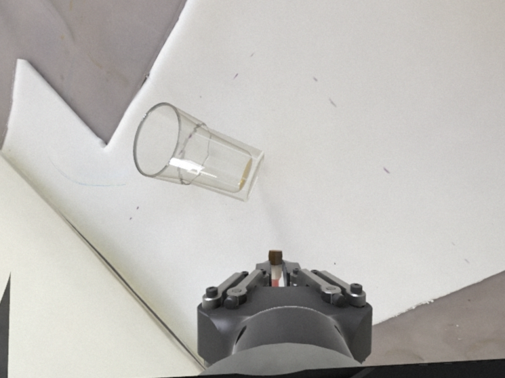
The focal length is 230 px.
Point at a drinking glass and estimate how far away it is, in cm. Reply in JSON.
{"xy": [200, 149], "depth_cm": 23.2}
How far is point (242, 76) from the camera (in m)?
0.255
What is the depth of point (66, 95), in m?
0.337
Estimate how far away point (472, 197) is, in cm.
24.2
